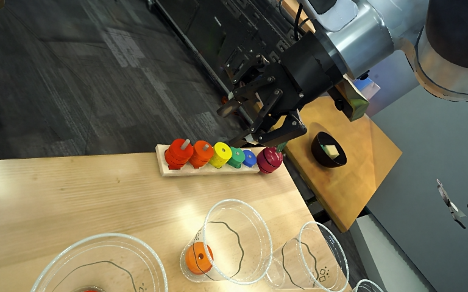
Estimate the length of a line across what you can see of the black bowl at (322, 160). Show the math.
Actual span ~ 15.7 cm
Edges: (313, 138), (341, 166)
Span in the image = sqrt((341 - 313)**2 + (166 - 138)**2) = 40 px
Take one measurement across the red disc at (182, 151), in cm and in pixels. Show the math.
Actual span ~ 3.6 cm
Edges: (171, 143), (190, 156)
Span in the image = sqrt((190 - 171)**2 + (156 - 143)**2) = 23 px
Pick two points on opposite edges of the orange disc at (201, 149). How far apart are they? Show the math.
Actual span ~ 3.6 cm
Edges: (195, 143), (210, 158)
Span in the image = sqrt((210 - 195)**2 + (158 - 143)**2) = 21 px
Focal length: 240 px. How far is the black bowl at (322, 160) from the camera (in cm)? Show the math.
Depth = focal length * actual span / span in the image = 240 * 15.7 / 40 = 94.2 cm
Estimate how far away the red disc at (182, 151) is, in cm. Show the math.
Depth = focal length * actual span / span in the image = 240 * 3.6 / 23 = 37.6 cm
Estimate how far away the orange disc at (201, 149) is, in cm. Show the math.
Depth = focal length * actual span / span in the image = 240 * 3.6 / 21 = 41.1 cm
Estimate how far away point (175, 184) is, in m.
0.39
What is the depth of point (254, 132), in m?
0.32
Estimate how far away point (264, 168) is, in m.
0.51
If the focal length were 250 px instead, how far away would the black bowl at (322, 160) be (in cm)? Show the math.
Depth = focal length * actual span / span in the image = 250 * 15.7 / 40 = 98.1 cm
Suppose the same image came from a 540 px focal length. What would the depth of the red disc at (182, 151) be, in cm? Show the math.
Depth = focal length * actual span / span in the image = 540 * 3.6 / 23 = 84.5 cm
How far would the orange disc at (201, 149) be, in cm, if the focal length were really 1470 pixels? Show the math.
Depth = focal length * actual span / span in the image = 1470 * 3.6 / 21 = 252.0 cm
